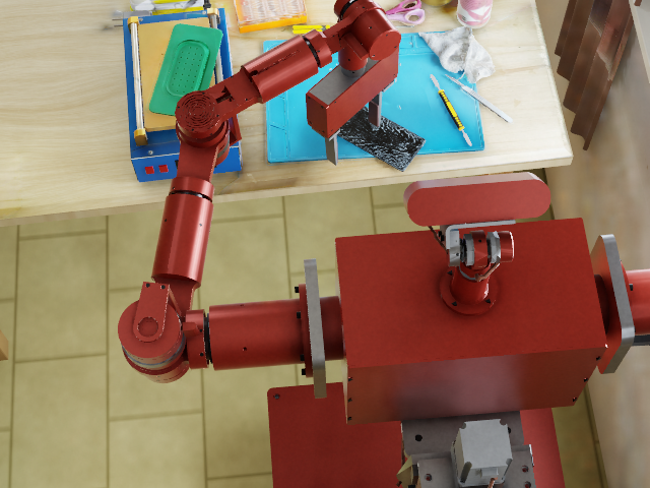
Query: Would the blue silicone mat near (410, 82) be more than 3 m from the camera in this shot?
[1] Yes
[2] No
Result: 2
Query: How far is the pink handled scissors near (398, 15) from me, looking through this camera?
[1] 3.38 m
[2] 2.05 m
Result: 2
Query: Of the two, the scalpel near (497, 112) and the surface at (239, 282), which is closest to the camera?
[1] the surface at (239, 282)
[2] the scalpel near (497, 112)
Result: 2
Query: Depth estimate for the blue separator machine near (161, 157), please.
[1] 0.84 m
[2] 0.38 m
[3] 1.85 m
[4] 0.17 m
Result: 3
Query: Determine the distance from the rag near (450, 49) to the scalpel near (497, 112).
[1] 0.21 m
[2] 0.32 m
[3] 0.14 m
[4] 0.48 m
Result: 3
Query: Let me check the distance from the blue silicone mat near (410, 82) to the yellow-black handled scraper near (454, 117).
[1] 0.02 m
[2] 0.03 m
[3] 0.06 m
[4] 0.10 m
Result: 4
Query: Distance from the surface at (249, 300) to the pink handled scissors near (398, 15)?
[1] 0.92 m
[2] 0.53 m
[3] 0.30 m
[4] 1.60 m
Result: 1
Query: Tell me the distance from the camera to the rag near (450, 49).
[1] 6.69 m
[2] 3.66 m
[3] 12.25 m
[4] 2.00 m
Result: 4
